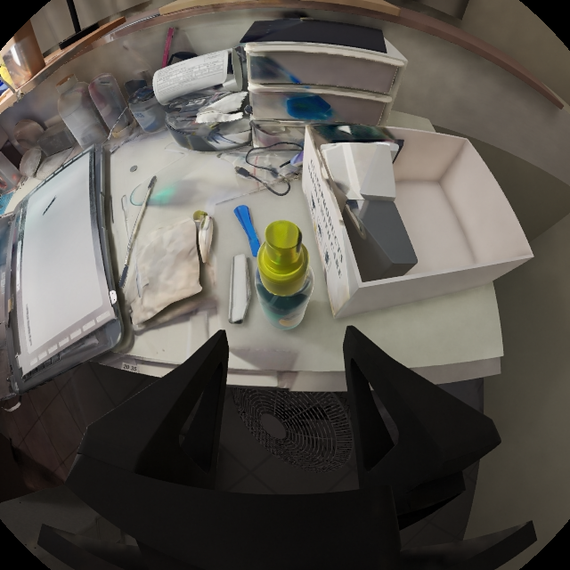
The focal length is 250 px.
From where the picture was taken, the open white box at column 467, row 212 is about 27.2 cm away.
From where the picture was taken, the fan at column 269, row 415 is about 66.5 cm away.
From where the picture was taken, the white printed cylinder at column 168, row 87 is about 25.8 cm away.
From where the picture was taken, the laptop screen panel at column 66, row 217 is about 27.3 cm away.
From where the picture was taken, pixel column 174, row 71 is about 24.6 cm away.
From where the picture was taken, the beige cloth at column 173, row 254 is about 26.6 cm away.
